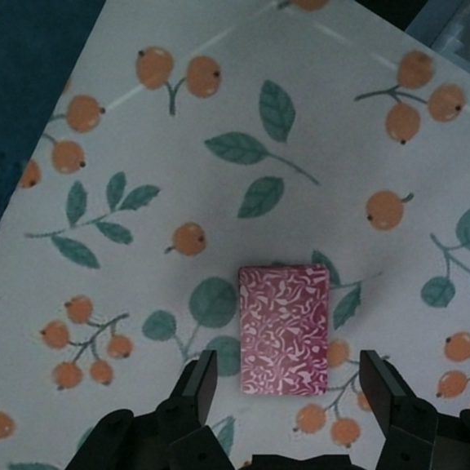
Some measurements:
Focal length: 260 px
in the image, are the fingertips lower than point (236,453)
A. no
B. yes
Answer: A
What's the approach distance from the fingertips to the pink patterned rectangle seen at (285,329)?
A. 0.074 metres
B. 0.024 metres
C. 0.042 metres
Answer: B
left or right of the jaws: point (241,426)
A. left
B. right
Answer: A
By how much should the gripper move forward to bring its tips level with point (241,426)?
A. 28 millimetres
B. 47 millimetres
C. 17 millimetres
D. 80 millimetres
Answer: A
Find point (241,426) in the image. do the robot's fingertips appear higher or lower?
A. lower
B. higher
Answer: B
